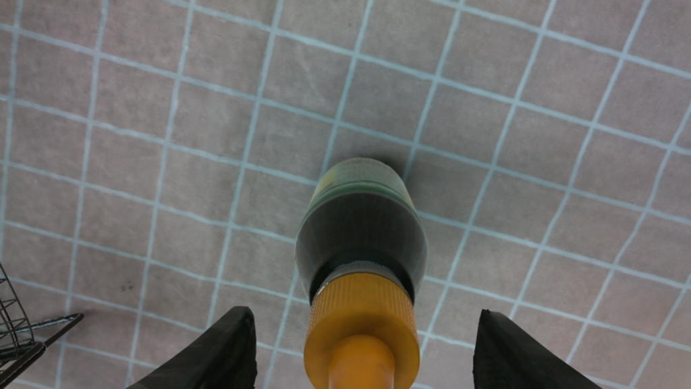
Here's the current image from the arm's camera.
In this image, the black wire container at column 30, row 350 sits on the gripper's left.
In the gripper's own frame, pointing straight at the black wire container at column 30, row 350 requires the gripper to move down.
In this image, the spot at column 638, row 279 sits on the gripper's right.
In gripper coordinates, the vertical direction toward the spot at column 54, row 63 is up.
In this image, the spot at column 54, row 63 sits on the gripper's left.
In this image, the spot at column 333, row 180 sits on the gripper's left.
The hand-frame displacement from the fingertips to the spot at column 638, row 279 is 17.4 cm right, 5.6 cm down and 14.3 cm forward.
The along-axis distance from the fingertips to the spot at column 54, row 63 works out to 14.9 cm.
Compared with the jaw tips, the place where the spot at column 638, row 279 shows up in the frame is higher.
